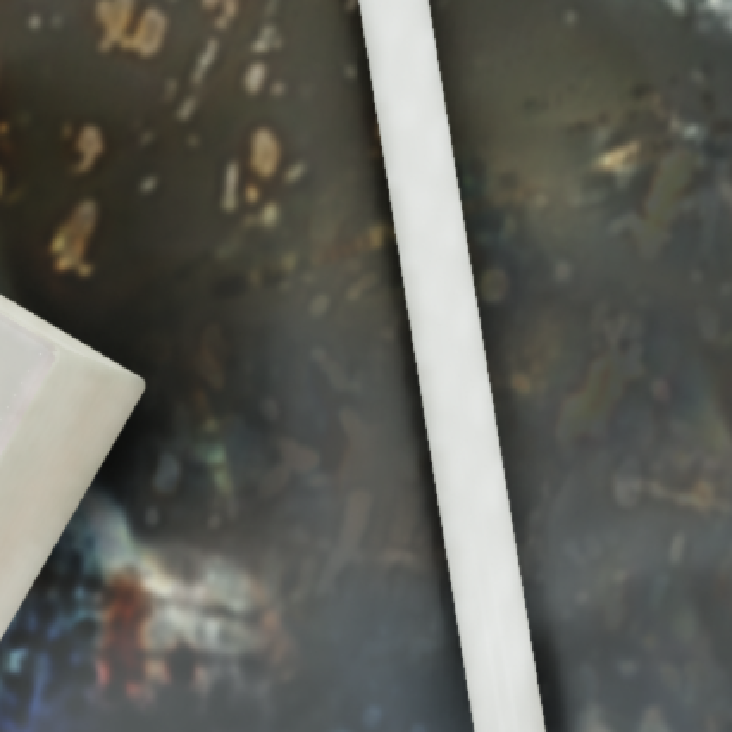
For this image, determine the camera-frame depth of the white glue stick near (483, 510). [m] Around 0.163m.
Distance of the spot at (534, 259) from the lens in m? The spot at (534, 259) sits about 0.177m away.
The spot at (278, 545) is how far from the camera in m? Depth: 0.172m.
